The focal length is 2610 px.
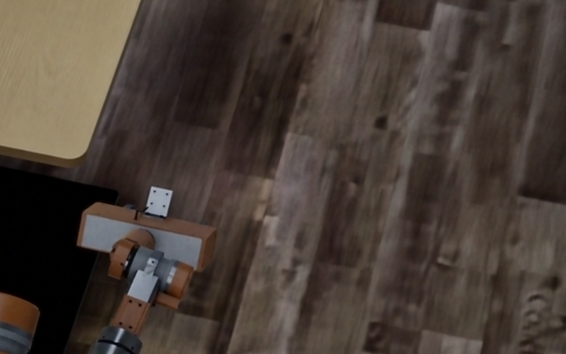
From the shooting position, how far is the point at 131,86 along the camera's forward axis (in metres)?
4.508

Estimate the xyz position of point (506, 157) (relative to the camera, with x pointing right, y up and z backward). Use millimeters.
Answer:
(381, 34, -4441)

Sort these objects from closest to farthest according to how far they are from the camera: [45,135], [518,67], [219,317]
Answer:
1. [45,135]
2. [219,317]
3. [518,67]

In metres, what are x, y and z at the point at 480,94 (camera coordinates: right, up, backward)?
(0.342, 0.142, -4.525)

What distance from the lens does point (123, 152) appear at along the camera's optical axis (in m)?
4.416

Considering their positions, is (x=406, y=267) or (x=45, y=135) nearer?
(x=45, y=135)

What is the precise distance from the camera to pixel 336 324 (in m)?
4.211

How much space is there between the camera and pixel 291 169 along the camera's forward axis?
14.460ft

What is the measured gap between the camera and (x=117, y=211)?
3.244 meters

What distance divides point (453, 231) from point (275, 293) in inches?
12.80

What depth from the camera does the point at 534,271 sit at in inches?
169.00

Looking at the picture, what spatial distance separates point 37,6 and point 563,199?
3.743ft

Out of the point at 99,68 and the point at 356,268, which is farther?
the point at 356,268

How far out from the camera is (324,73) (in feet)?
14.904

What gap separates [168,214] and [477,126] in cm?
56.4

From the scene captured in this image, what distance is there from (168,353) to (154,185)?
342 millimetres

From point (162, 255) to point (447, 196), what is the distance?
4.571 feet

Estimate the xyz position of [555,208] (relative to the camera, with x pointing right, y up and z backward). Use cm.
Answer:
(45.6, -5.3, -437.6)

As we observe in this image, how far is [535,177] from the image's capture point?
4.416 m

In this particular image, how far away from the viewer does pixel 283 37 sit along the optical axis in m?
4.591

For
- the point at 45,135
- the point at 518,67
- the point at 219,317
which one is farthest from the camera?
the point at 518,67

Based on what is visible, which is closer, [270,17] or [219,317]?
[219,317]

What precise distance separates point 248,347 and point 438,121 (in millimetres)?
578
